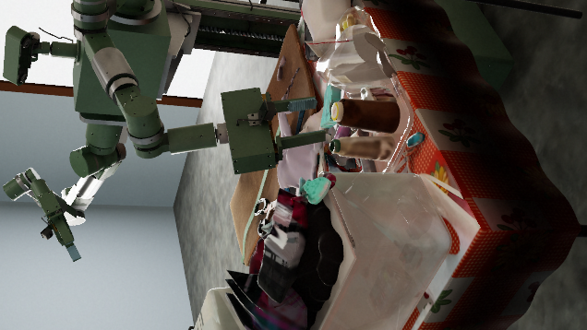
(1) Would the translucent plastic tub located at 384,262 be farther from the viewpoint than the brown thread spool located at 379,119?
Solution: no
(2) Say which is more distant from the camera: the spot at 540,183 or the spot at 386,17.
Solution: the spot at 386,17
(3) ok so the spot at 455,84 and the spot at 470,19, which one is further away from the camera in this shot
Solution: the spot at 470,19
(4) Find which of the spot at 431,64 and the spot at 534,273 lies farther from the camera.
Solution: the spot at 431,64
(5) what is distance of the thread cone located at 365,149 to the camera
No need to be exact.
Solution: 4 feet
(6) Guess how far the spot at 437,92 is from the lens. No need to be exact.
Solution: 4 feet
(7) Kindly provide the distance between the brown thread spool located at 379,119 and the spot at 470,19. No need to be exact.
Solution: 3 feet
